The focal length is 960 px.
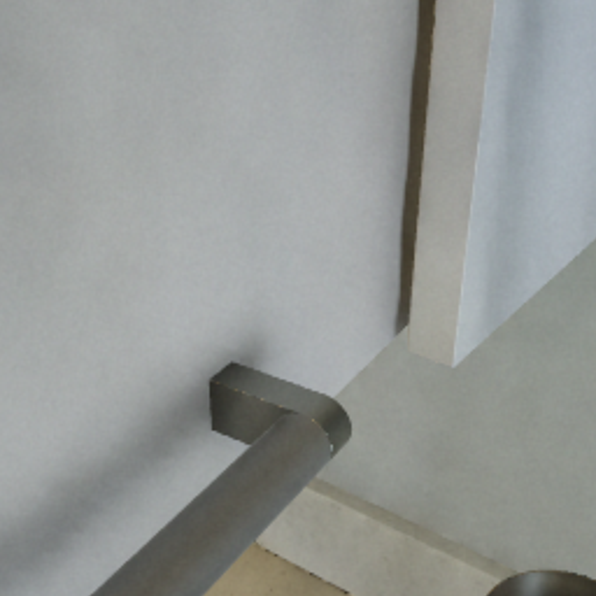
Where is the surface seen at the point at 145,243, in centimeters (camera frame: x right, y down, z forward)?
(-3.3, -1.2, 20.6)

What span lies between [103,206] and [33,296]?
2.4 cm

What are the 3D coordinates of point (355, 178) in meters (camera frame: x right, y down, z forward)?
(0.017, -0.035, 0.285)

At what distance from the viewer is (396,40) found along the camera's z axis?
0.285 m

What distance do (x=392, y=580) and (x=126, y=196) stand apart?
0.727 m

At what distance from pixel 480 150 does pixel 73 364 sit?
15.2 centimetres

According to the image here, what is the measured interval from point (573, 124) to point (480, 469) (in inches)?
18.46

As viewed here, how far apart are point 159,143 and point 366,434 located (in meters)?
0.656

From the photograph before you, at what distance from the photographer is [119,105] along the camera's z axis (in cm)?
18.8

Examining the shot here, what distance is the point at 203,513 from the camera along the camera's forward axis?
0.656 ft

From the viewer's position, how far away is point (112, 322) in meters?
0.203

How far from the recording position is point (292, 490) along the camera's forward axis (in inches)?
8.55

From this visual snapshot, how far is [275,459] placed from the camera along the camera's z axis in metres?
0.217

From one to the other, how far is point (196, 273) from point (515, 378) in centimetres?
53.2

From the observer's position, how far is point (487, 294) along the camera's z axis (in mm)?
335

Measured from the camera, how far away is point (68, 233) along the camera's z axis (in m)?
0.184

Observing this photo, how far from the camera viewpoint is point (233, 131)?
0.224 meters

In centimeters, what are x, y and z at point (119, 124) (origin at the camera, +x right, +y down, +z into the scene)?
(-3.5, -3.4, 18.9)
